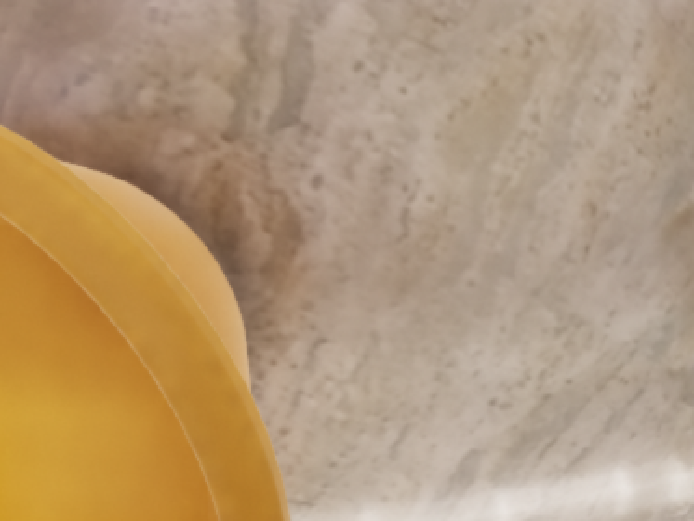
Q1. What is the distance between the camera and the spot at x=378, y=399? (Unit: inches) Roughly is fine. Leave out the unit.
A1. 5

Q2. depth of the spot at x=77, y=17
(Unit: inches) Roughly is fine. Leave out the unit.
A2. 4

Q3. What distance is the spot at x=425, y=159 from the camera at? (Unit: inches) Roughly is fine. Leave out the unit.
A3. 5

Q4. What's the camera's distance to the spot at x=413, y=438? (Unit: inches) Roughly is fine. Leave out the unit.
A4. 5

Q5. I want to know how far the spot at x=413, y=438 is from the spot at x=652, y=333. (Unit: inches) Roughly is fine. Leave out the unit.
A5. 2

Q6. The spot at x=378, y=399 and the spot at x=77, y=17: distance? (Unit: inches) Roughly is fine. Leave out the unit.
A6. 4

